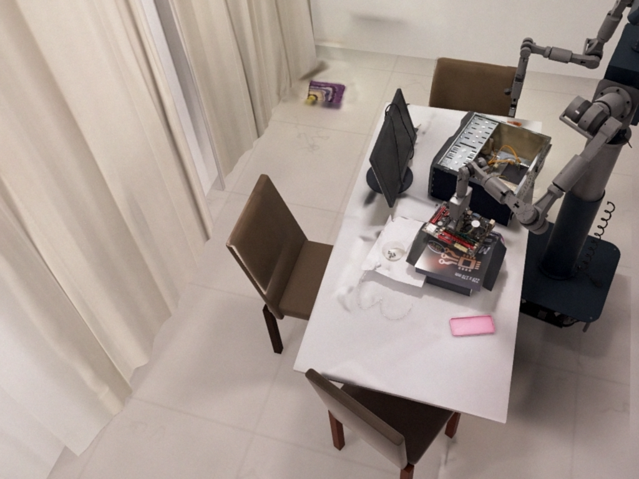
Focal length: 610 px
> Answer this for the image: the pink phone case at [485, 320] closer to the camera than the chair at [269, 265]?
Yes
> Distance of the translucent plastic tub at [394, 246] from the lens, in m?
2.55
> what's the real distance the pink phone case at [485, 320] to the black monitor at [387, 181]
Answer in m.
0.70
